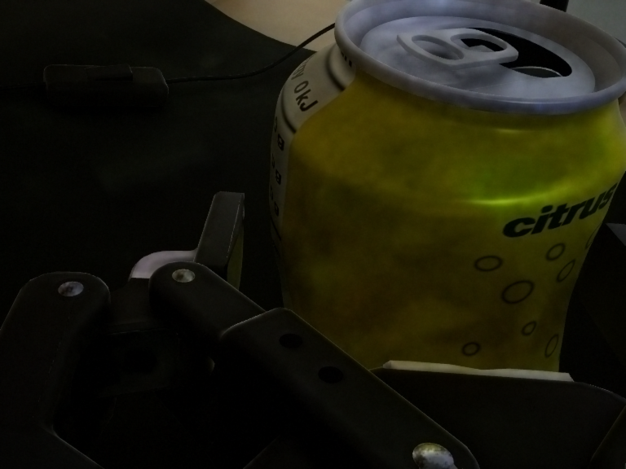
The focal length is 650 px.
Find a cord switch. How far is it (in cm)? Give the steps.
Pixel: (68, 86)
Opposite edges: (45, 84), (166, 85)
Size in pixels = sqrt((166 - 45)^2 + (85 - 84)^2) = 121 px
Actual size: about 5.7 cm
Distance = focal length * actual size / size in pixels = 650 * 5.7 / 121 = 30.6 cm
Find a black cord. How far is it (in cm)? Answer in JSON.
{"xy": [311, 37], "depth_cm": 38.5}
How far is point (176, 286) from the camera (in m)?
0.112
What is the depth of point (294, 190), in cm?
12.6
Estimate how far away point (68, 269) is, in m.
0.241
